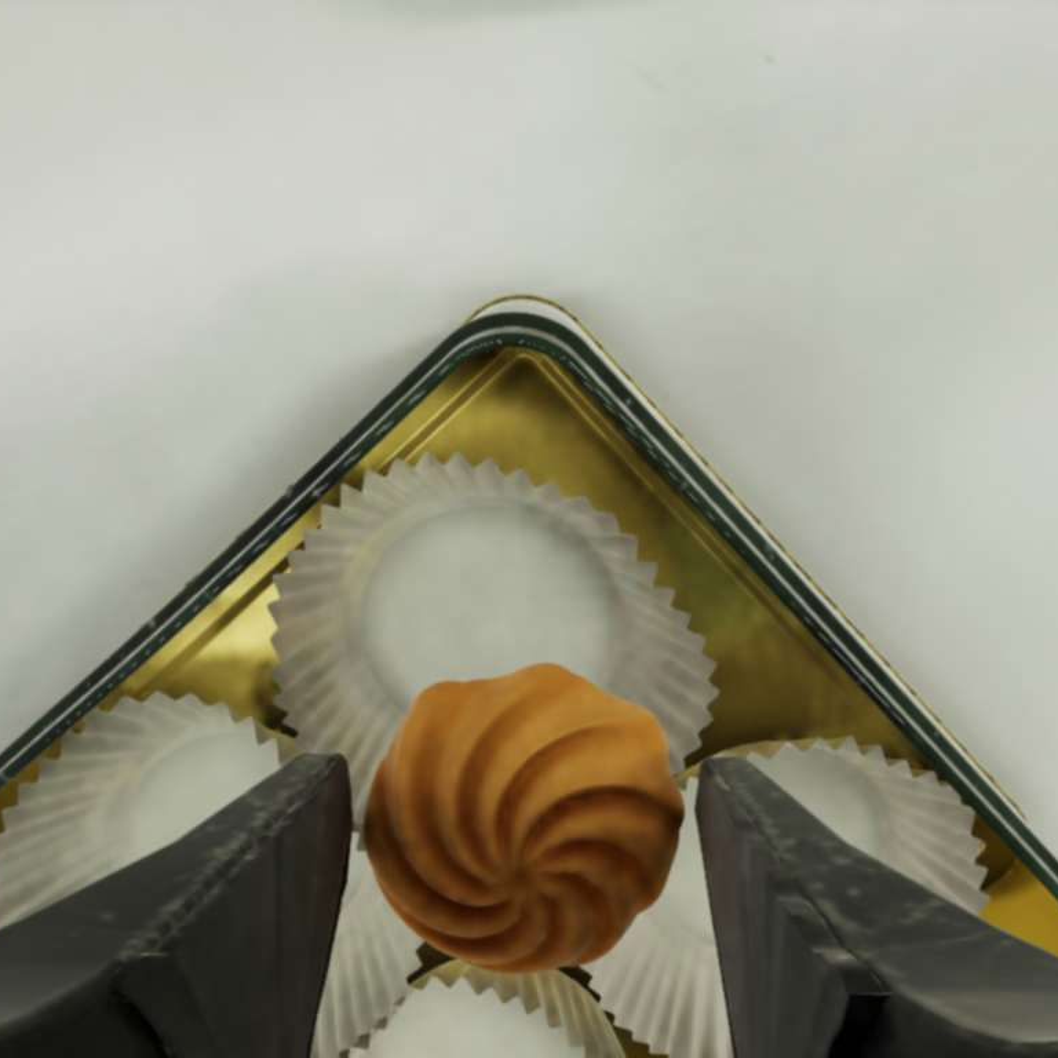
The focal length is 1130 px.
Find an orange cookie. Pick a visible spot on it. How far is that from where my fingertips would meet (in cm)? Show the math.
Where the fingertips would meet: pixel (520, 753), depth ~ 14.5 cm
Orange cookie: pixel (511, 780), depth ~ 13.8 cm
Forward = object depth - fingertip depth = 13.8 - 14.5 = -0.7 cm
Right of the fingertips ~ -0.1 cm
Down from the fingertips ~ 0.2 cm
Straight-line distance = sqrt(forward**2 + right**2 + down**2) = sqrt((-0.7)**2 + (-0.1)**2 + 0.2**2) = 0.7 cm
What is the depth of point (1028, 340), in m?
0.222
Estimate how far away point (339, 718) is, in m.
0.219
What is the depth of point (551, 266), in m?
0.215
